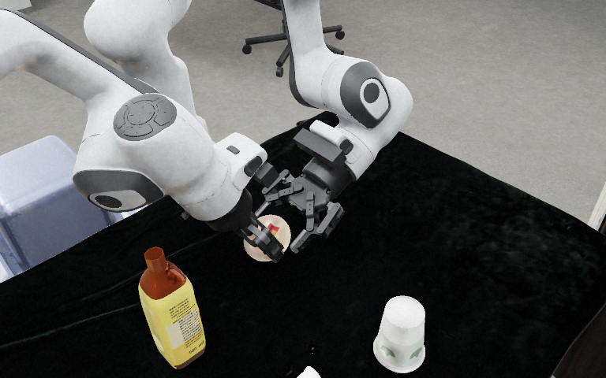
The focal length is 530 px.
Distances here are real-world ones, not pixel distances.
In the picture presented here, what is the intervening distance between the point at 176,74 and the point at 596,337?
985mm

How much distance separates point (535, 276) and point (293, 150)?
54.9 centimetres

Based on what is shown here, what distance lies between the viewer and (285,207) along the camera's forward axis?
3.348ft

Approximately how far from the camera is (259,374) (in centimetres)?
75.0

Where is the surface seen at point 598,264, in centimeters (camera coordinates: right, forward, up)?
(49.4, 88.7, -12.6)

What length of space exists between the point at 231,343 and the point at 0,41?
19.69 inches

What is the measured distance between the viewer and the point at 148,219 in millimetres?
1007

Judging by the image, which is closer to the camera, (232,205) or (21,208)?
(232,205)

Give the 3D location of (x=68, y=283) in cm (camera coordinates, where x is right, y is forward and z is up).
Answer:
(-39.3, 89.0, -15.9)

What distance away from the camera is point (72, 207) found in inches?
43.05

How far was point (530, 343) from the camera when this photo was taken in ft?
2.542

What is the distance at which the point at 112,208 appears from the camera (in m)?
0.662

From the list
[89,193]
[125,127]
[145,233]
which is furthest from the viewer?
[145,233]

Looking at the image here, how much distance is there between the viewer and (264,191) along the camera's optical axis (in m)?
0.914

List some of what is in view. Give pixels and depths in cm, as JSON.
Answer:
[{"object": "yellow bottle", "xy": [173, 333], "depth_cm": 70.3}]

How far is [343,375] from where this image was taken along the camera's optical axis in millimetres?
745

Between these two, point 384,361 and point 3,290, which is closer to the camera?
point 384,361

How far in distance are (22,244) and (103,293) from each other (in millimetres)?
300
